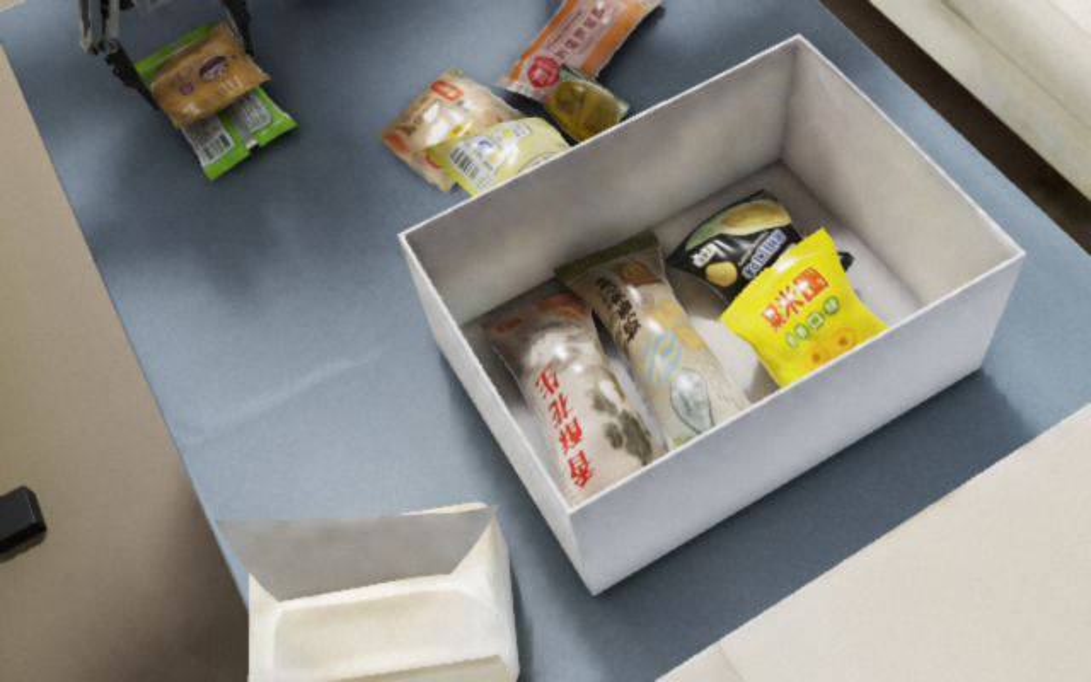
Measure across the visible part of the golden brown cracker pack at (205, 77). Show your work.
Physical size ≈ 7.9 cm
Edge pixels: (163, 108), (244, 51)
Size in the image = √((244 - 163)² + (108 - 51)²) = 99 px
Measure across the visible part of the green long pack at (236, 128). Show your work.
Physical size ≈ 7.1 cm
Edge pixels: (197, 153), (274, 104)
Size in the image = √((274 - 197)² + (153 - 104)²) = 91 px
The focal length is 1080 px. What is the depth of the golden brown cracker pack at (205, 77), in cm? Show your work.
Depth = focal length × physical size / size in the image = 1080 × 7.9 / 99 = 86.2 cm
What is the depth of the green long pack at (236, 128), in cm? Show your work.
Depth = focal length × physical size / size in the image = 1080 × 7.1 / 91 = 84.3 cm
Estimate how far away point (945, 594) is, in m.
0.50
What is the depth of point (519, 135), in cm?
75.5
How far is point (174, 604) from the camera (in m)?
1.27
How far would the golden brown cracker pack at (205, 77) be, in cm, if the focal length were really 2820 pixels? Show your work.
Depth = focal length × physical size / size in the image = 2820 × 7.9 / 99 = 225.0 cm
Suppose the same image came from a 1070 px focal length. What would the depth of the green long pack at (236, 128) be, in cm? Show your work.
Depth = focal length × physical size / size in the image = 1070 × 7.1 / 91 = 83.5 cm
